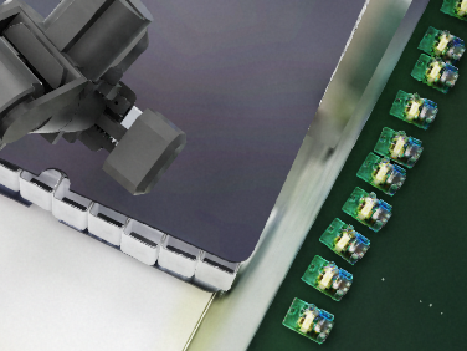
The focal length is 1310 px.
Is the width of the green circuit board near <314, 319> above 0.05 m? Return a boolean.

False

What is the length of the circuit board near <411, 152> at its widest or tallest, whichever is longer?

0.04 m

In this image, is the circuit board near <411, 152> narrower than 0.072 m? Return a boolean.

True

